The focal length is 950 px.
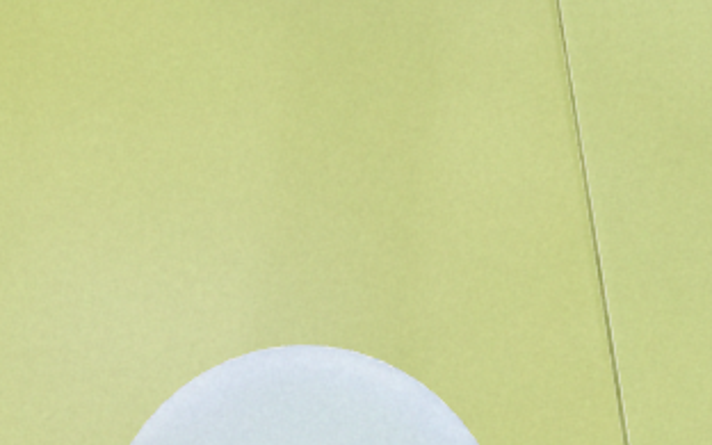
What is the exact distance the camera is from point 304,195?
0.988 feet

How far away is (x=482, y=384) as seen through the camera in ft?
0.92

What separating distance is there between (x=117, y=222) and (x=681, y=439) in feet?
0.59

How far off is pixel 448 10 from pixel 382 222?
82mm

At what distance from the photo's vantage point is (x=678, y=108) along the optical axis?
0.32 meters

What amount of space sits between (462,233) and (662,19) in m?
0.10

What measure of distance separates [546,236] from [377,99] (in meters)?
0.07

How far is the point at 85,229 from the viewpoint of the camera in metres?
0.29

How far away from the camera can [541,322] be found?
0.29m

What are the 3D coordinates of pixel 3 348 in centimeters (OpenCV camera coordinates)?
(-10.6, 3.8, 28.0)

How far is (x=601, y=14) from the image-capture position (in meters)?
0.33

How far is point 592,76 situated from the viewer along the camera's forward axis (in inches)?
12.58

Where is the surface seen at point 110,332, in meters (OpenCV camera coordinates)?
(-0.074, 0.033, 0.283)

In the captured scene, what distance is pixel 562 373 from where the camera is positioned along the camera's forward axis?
28.3cm

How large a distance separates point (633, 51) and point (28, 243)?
0.21 metres

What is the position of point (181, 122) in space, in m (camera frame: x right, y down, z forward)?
(-0.058, -0.033, 0.309)

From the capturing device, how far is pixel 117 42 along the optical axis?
0.32 meters
